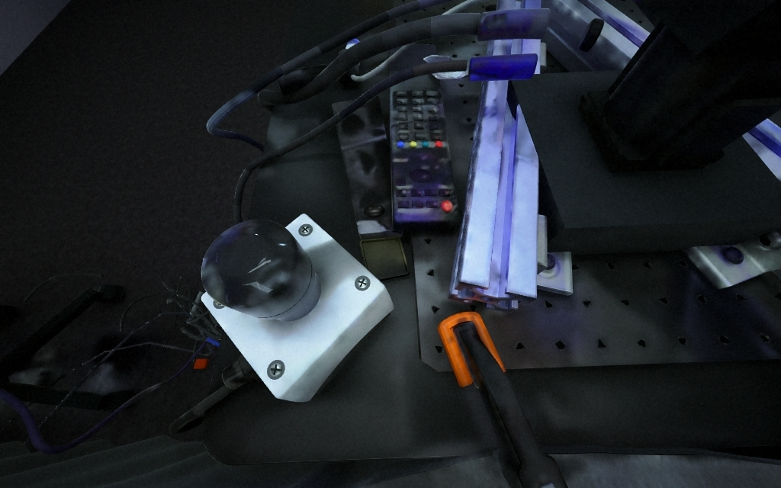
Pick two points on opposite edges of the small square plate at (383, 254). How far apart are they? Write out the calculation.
Actual size ≈ 3.4 cm
Endpoints: (379, 237), (389, 279)
Apparent size = √((389 − 379)² + (279 − 237)²) = 43 px
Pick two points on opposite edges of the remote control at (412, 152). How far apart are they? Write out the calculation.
Actual size ≈ 4.8 cm
Endpoints: (390, 153), (449, 152)
Apparent size = √((449 − 390)² + (153 − 152)²) = 59 px
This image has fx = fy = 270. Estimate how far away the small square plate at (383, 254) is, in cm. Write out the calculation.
Depth = focal length × actual size ÷ apparent size = 270 × 3.4 ÷ 43 = 21.3 cm
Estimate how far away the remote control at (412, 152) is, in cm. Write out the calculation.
Depth = focal length × actual size ÷ apparent size = 270 × 4.8 ÷ 59 = 22.0 cm
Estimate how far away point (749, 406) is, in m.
0.16
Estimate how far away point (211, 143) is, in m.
1.26
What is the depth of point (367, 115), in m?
0.26
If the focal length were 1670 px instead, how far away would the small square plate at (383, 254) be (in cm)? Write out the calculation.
Depth = focal length × actual size ÷ apparent size = 1670 × 3.4 ÷ 43 = 132.0 cm
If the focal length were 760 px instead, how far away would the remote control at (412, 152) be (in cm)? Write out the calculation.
Depth = focal length × actual size ÷ apparent size = 760 × 4.8 ÷ 59 = 61.8 cm
